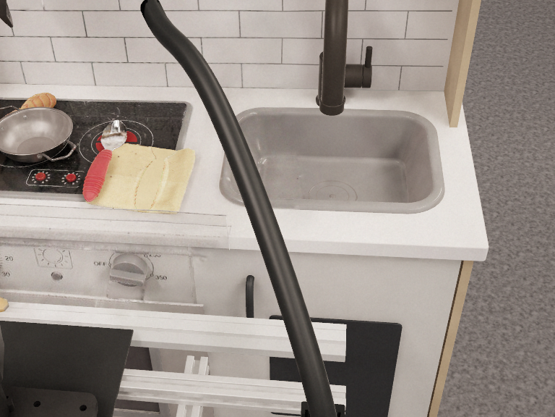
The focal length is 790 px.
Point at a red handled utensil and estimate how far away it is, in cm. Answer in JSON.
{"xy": [95, 177], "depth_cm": 88.1}
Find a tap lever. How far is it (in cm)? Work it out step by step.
Pixel: (367, 69)
Endpoints: (366, 88), (369, 45)
Size in the image = sqrt((369 - 366)^2 + (88 - 45)^2) = 43 px
Real size: about 5.2 cm
Depth = focal length * real size / size in the image = 790 * 5.2 / 43 = 95.5 cm
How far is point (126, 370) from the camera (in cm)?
70.5
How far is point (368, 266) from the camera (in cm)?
83.4
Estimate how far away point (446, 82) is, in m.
0.96
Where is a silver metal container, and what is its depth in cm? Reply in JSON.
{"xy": [24, 126], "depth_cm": 97.8}
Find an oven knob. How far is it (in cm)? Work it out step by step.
Pixel: (133, 265)
Endpoints: (112, 264), (146, 275)
Size in the image = sqrt((146 - 112)^2 + (275 - 264)^2) = 36 px
Real size: about 4.0 cm
Depth = focal length * real size / size in the image = 790 * 4.0 / 36 = 87.8 cm
